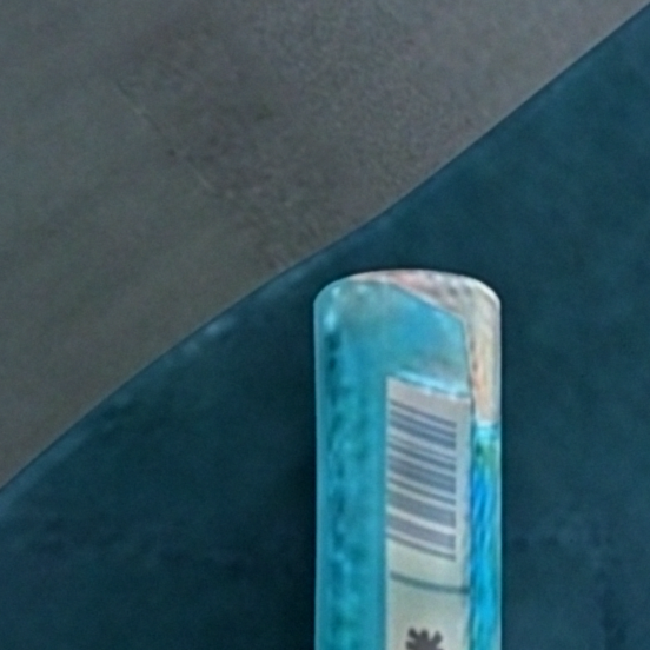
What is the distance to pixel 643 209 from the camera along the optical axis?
291 mm

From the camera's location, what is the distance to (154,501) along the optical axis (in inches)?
8.19

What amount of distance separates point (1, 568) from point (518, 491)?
0.491 ft

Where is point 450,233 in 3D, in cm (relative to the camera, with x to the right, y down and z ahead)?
(4.1, -2.8, 26.1)

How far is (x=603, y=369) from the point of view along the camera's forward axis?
10.46 inches

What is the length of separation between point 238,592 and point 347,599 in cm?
5.2

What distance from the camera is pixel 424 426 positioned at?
6.69 inches

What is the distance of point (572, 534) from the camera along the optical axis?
0.24 metres

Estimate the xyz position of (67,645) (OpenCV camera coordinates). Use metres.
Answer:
(-0.064, 0.080, 0.191)

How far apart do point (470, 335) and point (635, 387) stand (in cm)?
11.8

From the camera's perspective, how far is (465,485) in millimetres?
169

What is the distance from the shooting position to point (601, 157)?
29.1 centimetres

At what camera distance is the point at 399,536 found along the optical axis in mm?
164

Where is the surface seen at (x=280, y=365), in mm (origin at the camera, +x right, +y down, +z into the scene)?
(-12, 13, 230)

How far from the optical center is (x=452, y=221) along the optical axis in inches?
10.35
